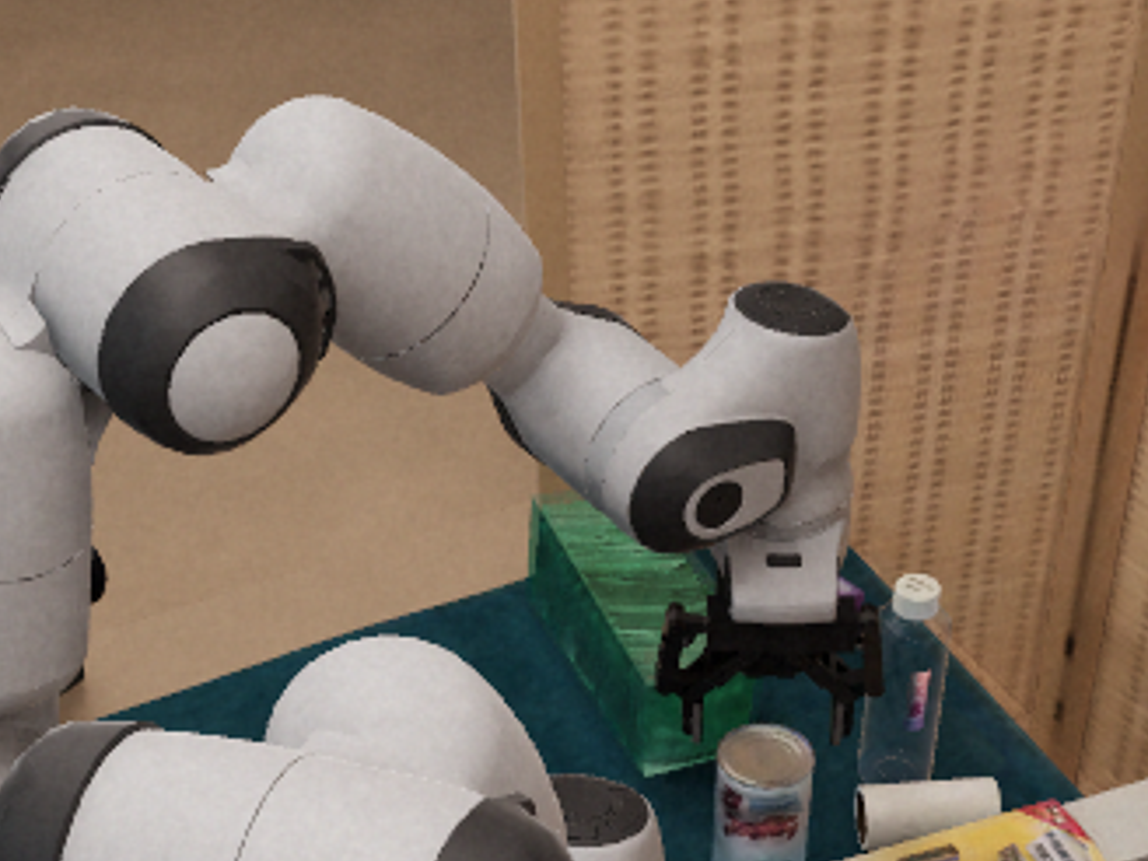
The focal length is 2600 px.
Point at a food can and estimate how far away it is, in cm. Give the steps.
Location: (754, 848)
Edges: (714, 810), (807, 818)
Span in pixels = sqrt((807 - 714)**2 + (818 - 810)**2) = 93 px
Physical span ~ 6.3 cm
Distance = focal length * physical span / span in pixels = 2600 * 6.3 / 93 = 176.1 cm
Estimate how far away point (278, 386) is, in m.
1.206
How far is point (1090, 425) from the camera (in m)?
2.194
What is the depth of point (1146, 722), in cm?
233.7
